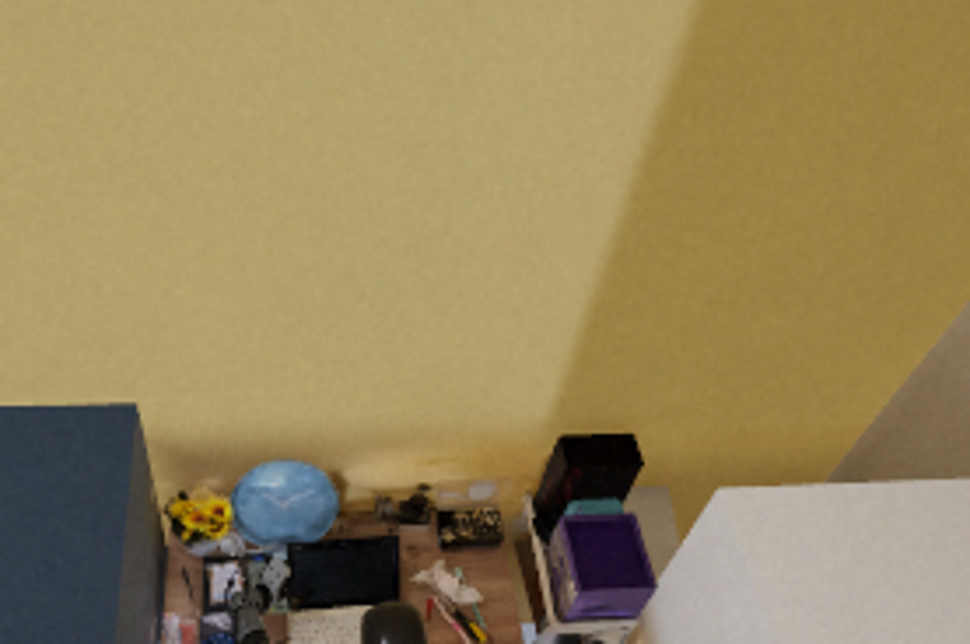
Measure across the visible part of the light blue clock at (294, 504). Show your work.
Physical size ~ 25.1 cm
Edge pixels: (231, 504), (339, 504)
Size in the image = 339 - 231 = 108 px
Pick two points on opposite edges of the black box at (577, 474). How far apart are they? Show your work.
Physical size ~ 27.0 cm
Edge pixels: (536, 491), (640, 449)
Size in the image = sqrt((640 - 536)**2 + (491 - 449)**2) = 112 px
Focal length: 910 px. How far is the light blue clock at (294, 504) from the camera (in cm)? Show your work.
Depth = focal length * physical size / size in the image = 910 * 25.1 / 108 = 211.5 cm
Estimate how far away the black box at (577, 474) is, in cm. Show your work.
Depth = focal length * physical size / size in the image = 910 * 27.0 / 112 = 219.4 cm
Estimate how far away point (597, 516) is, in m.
2.052
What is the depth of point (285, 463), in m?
2.065
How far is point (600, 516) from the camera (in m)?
2.054
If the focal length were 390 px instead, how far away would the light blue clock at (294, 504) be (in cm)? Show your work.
Depth = focal length * physical size / size in the image = 390 * 25.1 / 108 = 90.6 cm
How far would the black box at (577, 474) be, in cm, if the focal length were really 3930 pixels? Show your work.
Depth = focal length * physical size / size in the image = 3930 * 27.0 / 112 = 947.4 cm
